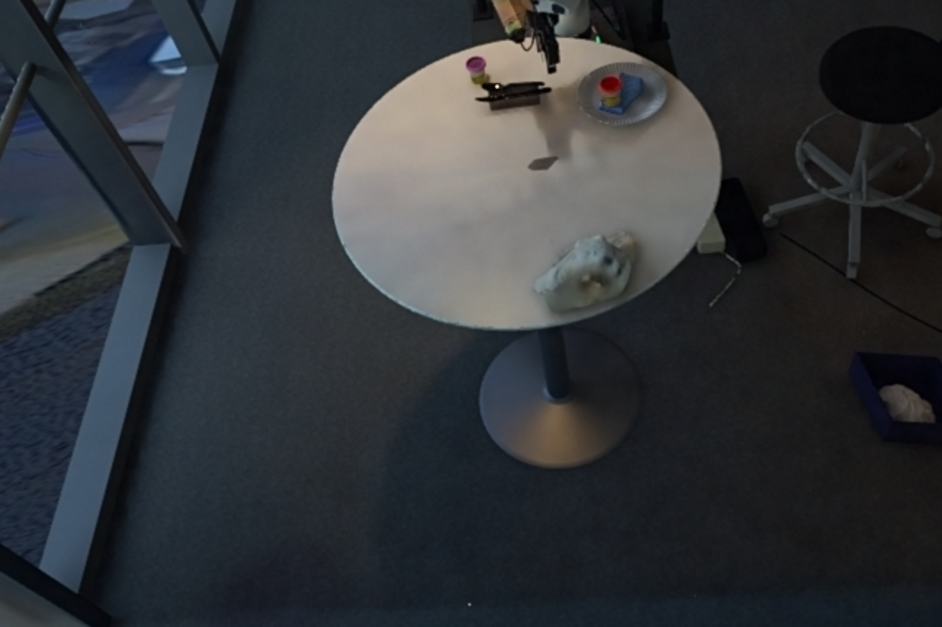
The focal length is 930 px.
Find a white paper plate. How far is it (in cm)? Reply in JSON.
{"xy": [655, 90], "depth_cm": 226.9}
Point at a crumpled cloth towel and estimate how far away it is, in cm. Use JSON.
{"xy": [578, 264], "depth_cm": 192.9}
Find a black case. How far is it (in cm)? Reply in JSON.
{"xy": [734, 194], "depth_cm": 343.0}
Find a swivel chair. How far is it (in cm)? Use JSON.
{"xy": [901, 88], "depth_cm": 277.4}
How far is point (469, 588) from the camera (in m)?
2.77
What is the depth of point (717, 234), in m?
3.32
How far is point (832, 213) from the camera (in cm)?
339.3
